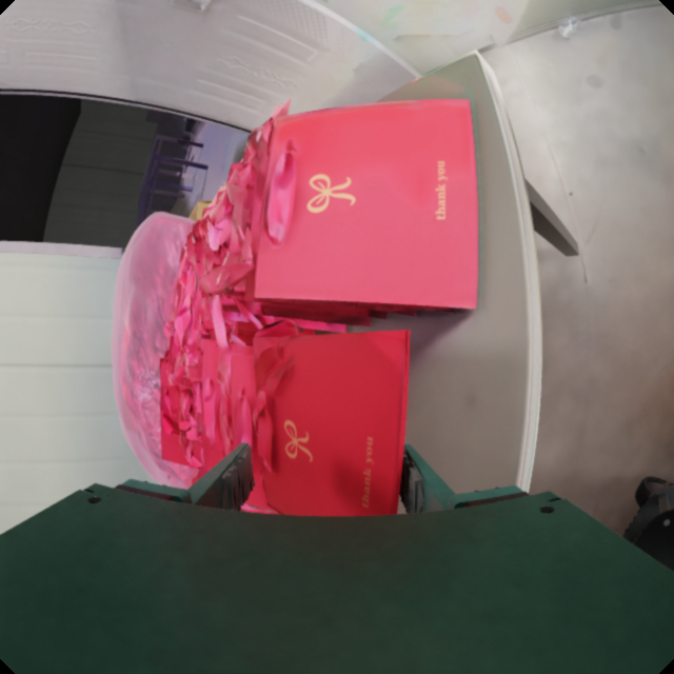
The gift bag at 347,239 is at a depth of 188 millimetres.
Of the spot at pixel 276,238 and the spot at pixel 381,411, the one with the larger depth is the spot at pixel 276,238.
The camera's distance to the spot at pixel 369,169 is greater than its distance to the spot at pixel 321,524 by 109 millimetres.
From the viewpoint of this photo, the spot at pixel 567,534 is 53 millimetres away.
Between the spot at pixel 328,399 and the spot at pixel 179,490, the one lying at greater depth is the spot at pixel 328,399.
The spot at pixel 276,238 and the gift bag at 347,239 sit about 47 millimetres from each other.
